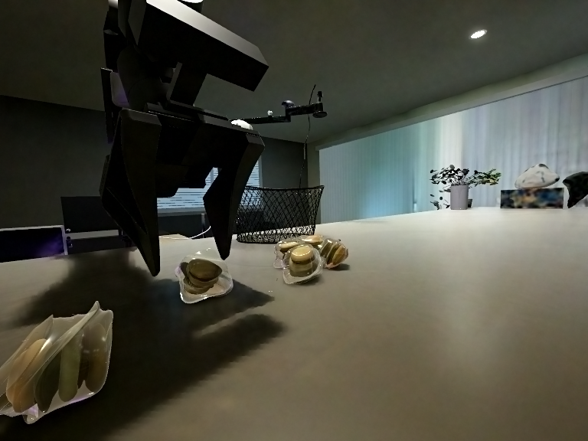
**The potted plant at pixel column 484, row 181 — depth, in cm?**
123.3 centimeters

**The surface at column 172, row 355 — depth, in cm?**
12.4 centimeters

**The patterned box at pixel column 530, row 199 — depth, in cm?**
120.8 centimeters

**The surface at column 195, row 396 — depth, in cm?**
9.7 centimeters

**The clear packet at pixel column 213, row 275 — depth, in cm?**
20.0 centimeters

